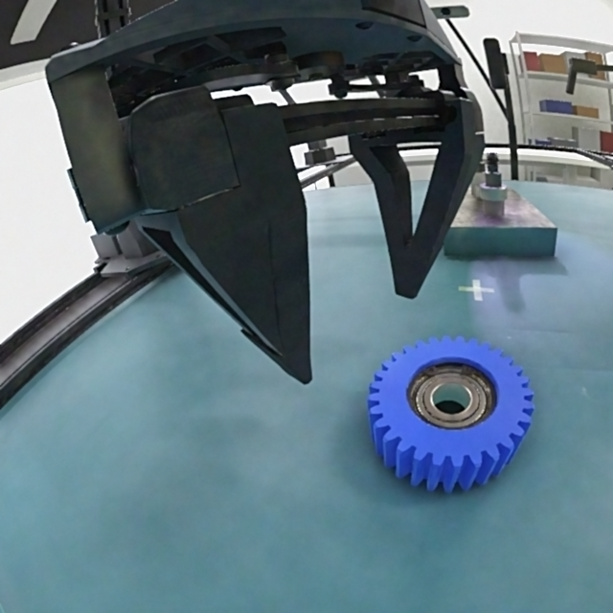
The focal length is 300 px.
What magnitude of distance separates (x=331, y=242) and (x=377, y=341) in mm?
168

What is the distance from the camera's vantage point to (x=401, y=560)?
68 mm

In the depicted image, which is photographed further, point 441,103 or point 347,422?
point 347,422

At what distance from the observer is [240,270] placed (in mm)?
55

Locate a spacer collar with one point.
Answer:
(496, 193)

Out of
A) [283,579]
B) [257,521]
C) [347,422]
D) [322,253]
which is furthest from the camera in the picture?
[322,253]

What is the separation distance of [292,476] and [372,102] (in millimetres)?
130

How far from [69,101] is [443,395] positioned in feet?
0.47

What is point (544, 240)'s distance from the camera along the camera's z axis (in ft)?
0.61

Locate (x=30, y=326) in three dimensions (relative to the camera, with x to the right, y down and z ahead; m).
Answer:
(-0.406, 0.029, 0.316)

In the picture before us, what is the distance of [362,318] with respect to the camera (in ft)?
0.60

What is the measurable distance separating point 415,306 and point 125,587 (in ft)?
0.69

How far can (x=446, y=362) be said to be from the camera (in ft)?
0.37

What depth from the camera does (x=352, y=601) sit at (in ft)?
0.20

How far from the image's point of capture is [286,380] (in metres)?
0.15

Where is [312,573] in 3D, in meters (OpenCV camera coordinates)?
(0.002, 0.085, 0.071)

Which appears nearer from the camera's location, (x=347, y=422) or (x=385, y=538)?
(x=385, y=538)

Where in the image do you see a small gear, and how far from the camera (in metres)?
(476, 374), 0.106 metres

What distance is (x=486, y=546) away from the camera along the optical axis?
0.206 feet
